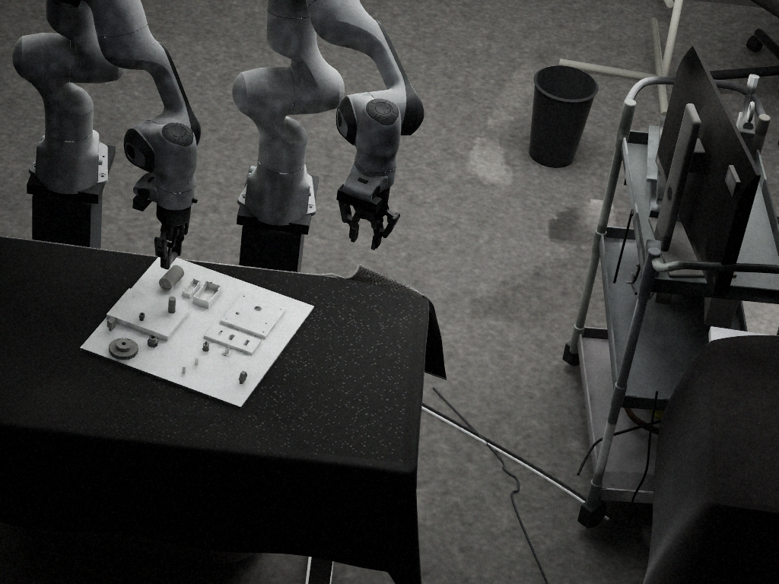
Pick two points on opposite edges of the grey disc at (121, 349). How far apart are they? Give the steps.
Actual size ≈ 6.3 cm
Edge pixels: (108, 349), (138, 349)
Apparent size = 138 − 108 = 30 px
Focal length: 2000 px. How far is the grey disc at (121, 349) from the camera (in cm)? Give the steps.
Distance from the camera = focal length × actual size ÷ apparent size = 2000 × 6.3 ÷ 30 = 420.0 cm
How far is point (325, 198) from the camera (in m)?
6.173
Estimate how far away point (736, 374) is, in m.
4.554
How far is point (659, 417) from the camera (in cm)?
530.6
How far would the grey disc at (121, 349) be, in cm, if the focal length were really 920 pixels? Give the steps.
Distance from the camera = focal length × actual size ÷ apparent size = 920 × 6.3 ÷ 30 = 193.2 cm
